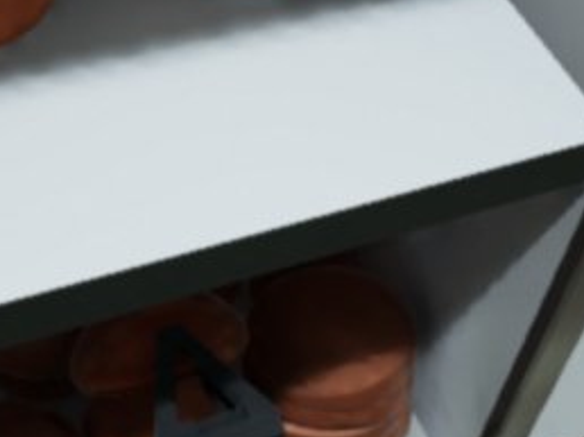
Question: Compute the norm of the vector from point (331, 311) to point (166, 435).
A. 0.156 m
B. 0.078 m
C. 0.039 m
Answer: A

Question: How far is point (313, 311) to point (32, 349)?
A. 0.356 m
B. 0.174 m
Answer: B

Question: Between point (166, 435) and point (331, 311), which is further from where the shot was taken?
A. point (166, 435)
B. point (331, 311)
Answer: B

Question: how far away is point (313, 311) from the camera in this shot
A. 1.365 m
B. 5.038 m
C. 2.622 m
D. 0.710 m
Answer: D

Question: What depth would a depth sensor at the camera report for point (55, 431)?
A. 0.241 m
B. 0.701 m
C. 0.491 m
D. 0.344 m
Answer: B

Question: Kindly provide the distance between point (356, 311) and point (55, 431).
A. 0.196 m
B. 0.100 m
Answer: A

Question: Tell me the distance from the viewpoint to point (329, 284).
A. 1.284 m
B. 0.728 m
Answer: B

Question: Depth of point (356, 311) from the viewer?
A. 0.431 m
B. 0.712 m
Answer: B

